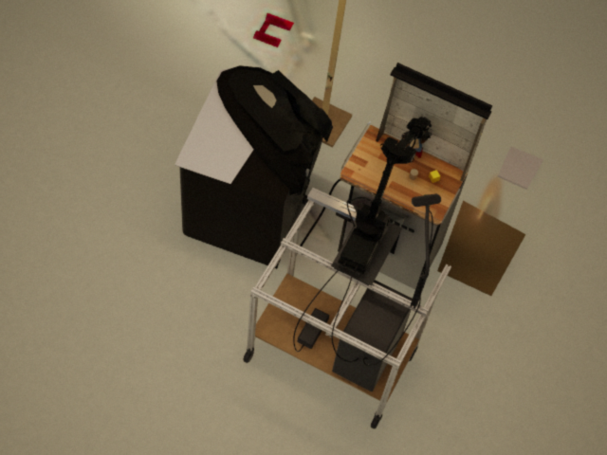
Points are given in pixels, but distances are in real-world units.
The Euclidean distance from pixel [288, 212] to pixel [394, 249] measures 0.41 m.
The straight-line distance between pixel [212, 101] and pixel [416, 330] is 1.14 m.
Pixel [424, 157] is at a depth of 4.07 m.
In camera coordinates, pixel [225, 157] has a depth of 4.07 m.
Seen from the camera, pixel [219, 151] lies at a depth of 4.08 m.
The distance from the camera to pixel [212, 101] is 4.18 m.
